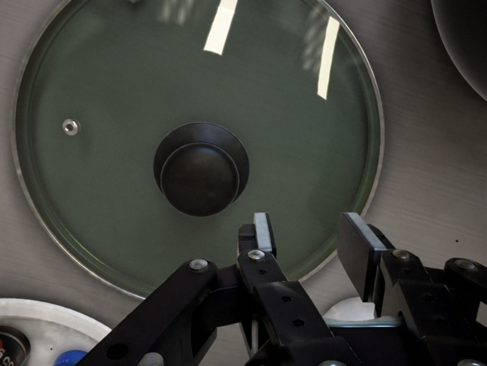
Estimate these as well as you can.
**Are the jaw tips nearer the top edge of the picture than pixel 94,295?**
yes

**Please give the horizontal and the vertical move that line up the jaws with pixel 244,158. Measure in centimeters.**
left 2.4 cm; up 1.6 cm

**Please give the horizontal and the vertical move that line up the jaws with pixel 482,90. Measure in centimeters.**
right 11.8 cm; up 5.6 cm

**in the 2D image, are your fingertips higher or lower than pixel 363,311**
higher

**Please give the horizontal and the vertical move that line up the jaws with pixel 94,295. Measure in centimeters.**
left 14.5 cm; down 10.8 cm

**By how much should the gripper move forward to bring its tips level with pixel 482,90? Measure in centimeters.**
roughly 7.3 cm

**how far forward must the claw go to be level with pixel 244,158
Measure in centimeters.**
roughly 7.2 cm

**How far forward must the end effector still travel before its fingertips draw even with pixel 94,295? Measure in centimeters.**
roughly 11.2 cm

